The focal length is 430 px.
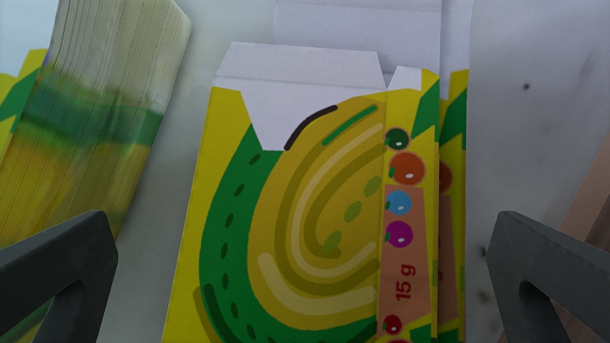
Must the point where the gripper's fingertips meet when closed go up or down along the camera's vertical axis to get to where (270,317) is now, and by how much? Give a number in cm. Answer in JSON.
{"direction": "down", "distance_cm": 2.5}

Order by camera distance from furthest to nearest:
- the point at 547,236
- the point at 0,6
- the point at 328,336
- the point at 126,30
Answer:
the point at 126,30
the point at 0,6
the point at 328,336
the point at 547,236

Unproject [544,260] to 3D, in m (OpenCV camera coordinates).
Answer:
(0.041, 0.015, 0.074)

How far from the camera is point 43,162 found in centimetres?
13.8

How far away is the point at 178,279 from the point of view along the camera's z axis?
0.119 metres

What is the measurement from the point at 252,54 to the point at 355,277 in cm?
7.6

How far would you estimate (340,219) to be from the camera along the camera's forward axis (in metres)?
0.122

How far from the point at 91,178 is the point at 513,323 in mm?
163

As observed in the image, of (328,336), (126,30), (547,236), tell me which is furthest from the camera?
(126,30)

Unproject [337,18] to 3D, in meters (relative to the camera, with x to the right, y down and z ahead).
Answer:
(0.010, -0.049, 0.139)

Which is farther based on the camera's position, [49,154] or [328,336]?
[49,154]

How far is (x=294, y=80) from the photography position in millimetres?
137

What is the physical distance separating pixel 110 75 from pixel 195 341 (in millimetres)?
104

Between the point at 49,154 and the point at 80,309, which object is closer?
the point at 80,309

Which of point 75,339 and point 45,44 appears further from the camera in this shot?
point 45,44

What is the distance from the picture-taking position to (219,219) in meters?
0.124

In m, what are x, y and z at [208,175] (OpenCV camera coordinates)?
(-0.029, 0.001, 0.128)

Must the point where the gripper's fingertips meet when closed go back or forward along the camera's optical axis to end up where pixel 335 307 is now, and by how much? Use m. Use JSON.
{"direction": "forward", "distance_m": 0.020}

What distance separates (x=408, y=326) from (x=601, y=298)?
59 millimetres

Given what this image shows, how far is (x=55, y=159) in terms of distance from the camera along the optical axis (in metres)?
0.143

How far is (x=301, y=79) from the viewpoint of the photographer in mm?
137

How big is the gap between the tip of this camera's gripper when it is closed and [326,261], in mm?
27

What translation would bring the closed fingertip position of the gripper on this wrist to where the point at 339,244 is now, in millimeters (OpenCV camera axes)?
(10, 7, 25)

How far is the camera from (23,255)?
0.066m

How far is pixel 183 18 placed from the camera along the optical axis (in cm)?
22.5

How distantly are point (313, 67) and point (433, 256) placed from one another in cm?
6.8
